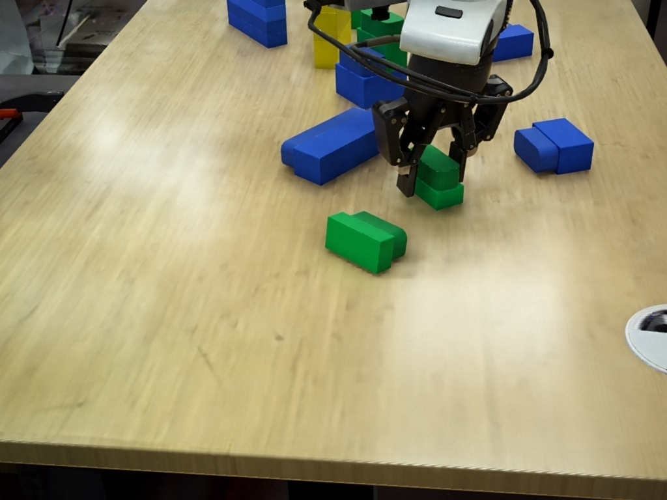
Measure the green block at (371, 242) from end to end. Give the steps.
Real span ~ 7.2 cm
Endpoints: (327, 220), (400, 257)
Apparent span = sqrt((400 - 327)**2 + (257 - 220)**2) = 82 px
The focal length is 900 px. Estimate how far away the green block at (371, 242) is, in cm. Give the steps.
Distance = focal length * real span / apparent span = 900 * 7.2 / 82 = 79.0 cm
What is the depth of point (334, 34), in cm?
114.7
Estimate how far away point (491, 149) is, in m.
0.972
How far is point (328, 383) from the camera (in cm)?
66.3
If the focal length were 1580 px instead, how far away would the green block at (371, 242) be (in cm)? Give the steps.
Distance = focal length * real span / apparent span = 1580 * 7.2 / 82 = 138.7 cm
